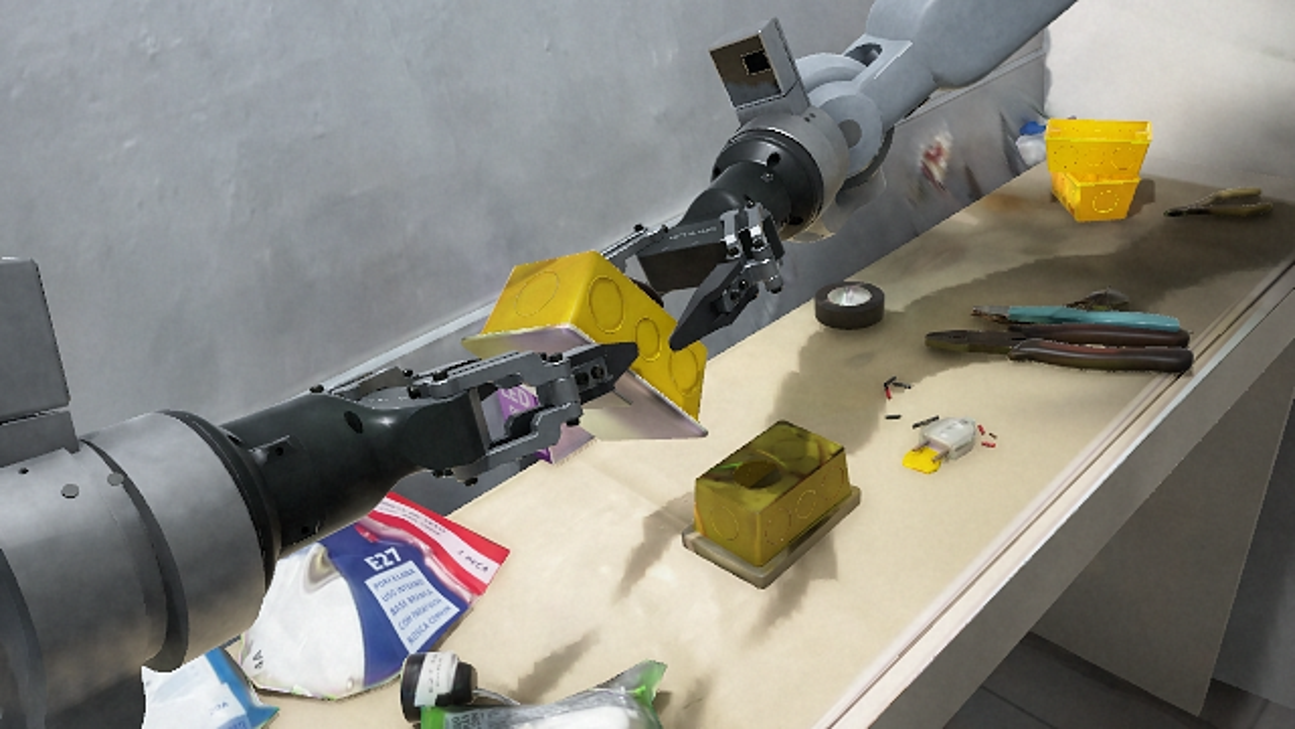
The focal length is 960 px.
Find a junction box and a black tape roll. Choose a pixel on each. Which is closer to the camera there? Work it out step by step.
Junction box: at (800, 495), depth ≈ 63.5 cm
Black tape roll: at (842, 312), depth ≈ 89.3 cm
Compare the depths: 63.5 < 89.3
Closer to the camera: junction box
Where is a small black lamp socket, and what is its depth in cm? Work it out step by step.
Pixel: (452, 683)
Opposite edges: (450, 650), (460, 704)
Apparent size = √((460 − 450)² + (704 − 650)²) = 55 px
Actual size ≈ 3.0 cm
Distance = focal length × actual size / apparent size = 960 × 3.0 / 55 = 52.4 cm
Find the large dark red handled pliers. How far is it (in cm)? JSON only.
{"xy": [1166, 345], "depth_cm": 81.0}
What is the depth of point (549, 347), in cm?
41.4
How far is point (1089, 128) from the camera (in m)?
1.083
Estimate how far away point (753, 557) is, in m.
0.625
